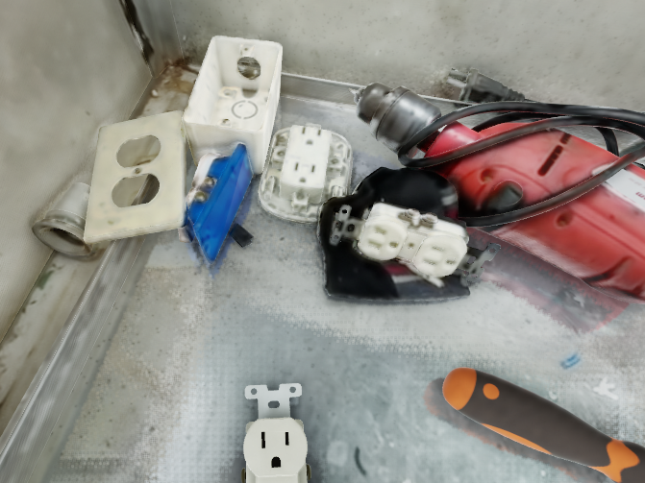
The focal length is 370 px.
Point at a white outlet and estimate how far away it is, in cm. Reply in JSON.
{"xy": [314, 176], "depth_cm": 28.0}
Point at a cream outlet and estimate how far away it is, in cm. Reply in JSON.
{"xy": [411, 246], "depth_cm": 25.0}
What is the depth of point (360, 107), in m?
0.289
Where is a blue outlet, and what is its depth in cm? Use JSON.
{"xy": [217, 179], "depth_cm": 26.0}
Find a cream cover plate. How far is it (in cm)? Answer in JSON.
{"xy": [141, 219], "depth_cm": 24.9}
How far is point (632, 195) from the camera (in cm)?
23.3
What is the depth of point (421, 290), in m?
0.260
